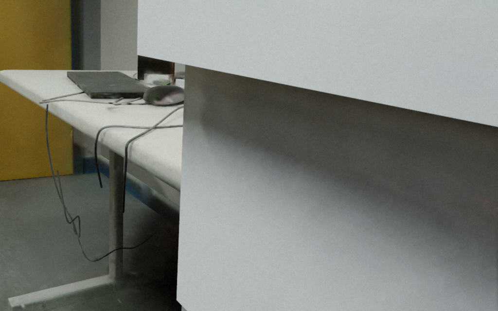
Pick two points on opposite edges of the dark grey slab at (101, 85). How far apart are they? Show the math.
Actual size ≈ 16.1 cm
Endpoints: (75, 85), (144, 85)
Size in pixels = 144 - 75 = 69 px
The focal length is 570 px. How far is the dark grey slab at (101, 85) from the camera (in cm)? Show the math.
Distance = focal length * actual size / size in pixels = 570 * 16.1 / 69 = 133.0 cm
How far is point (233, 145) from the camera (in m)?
0.237
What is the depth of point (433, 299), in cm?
15.1
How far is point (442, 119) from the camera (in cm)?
14.5
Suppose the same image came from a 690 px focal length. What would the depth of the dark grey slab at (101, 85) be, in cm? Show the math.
Distance = focal length * actual size / size in pixels = 690 * 16.1 / 69 = 161.0 cm
